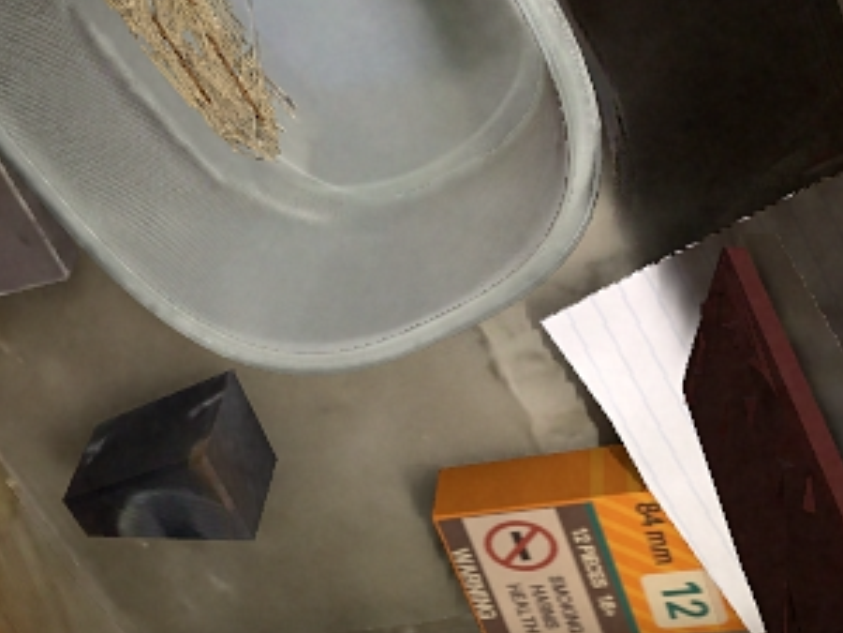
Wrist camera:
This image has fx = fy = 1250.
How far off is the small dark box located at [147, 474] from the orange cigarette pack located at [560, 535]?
approx. 11.0 cm
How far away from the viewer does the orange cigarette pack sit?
approx. 32.9 cm
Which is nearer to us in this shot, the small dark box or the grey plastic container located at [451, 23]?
the grey plastic container
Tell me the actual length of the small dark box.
approx. 5.8 cm
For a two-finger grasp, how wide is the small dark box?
approx. 4.1 cm
